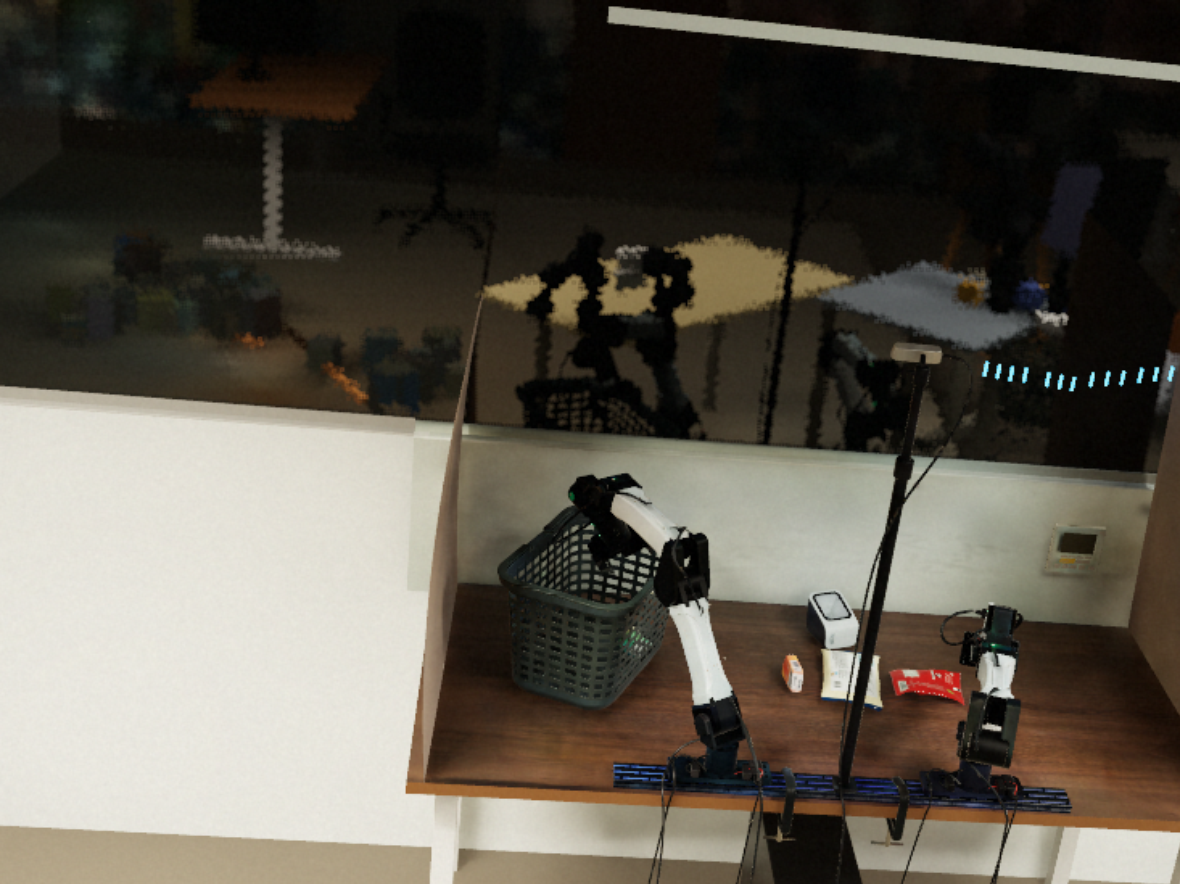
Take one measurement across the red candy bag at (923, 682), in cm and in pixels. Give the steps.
Actual span: about 15.7 cm
Endpoints: (892, 678), (960, 688)
Apparent span = sqrt((960 - 892)^2 + (688 - 678)^2) = 69 px
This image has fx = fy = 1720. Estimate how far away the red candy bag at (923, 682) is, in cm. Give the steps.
Distance = focal length * actual span / apparent span = 1720 * 15.7 / 69 = 391.4 cm
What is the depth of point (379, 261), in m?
3.69
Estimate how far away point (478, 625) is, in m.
3.80
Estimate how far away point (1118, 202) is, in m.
3.75
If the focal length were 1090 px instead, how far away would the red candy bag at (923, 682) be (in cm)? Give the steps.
Distance = focal length * actual span / apparent span = 1090 * 15.7 / 69 = 248.0 cm
